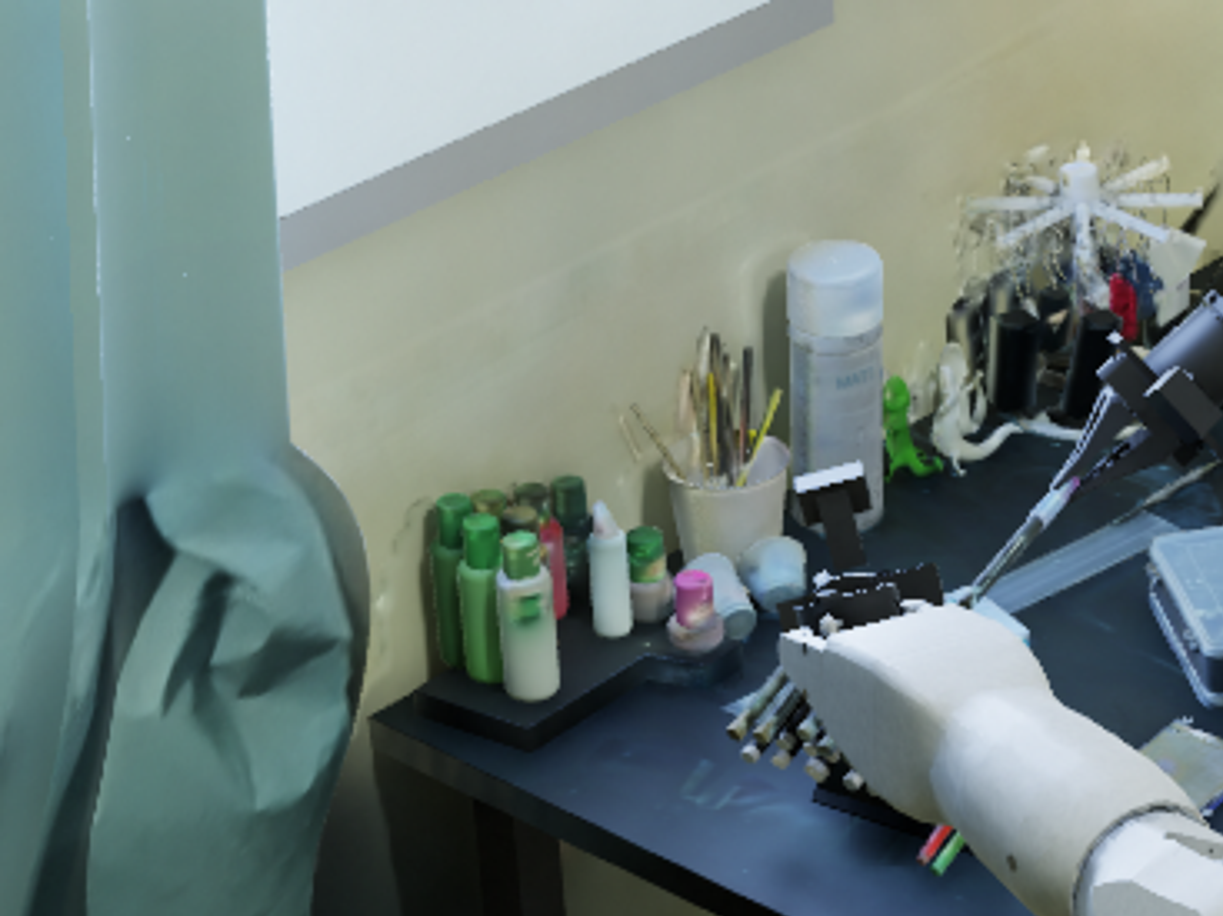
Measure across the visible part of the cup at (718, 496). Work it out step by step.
Real span ≈ 7.8 cm
Edge pixels: (670, 493), (782, 501)
Span in the image = √((782 - 670)² + (501 - 493)²) = 112 px
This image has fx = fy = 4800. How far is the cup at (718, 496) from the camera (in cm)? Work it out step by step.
Distance = focal length × real span / span in the image = 4800 × 7.8 / 112 = 334.3 cm
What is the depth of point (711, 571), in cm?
330.9
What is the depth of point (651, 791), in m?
3.150
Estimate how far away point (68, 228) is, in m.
2.845
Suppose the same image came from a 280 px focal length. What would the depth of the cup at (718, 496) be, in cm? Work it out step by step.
Distance = focal length × real span / span in the image = 280 × 7.8 / 112 = 19.5 cm
